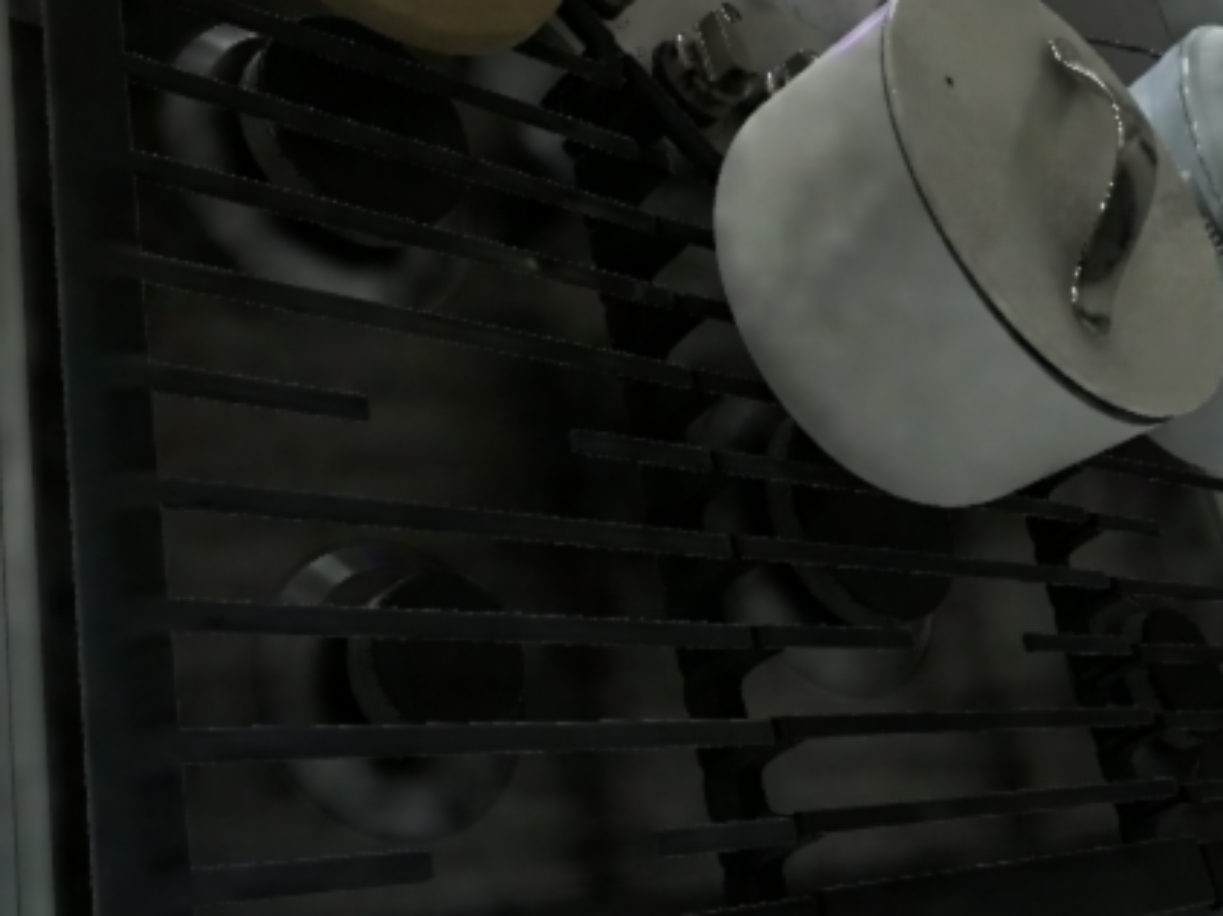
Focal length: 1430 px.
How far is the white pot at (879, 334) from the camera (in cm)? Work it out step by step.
Physical size ≈ 18.3 cm
Opposite edges: (770, 97), (1024, 486)
Apparent size = √((1024 − 770)² + (486 − 97)²) = 465 px
Depth = focal length × physical size / apparent size = 1430 × 18.3 / 465 = 56.3 cm
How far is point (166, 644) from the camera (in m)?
0.367
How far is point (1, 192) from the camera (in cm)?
43.5
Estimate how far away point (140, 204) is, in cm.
49.5
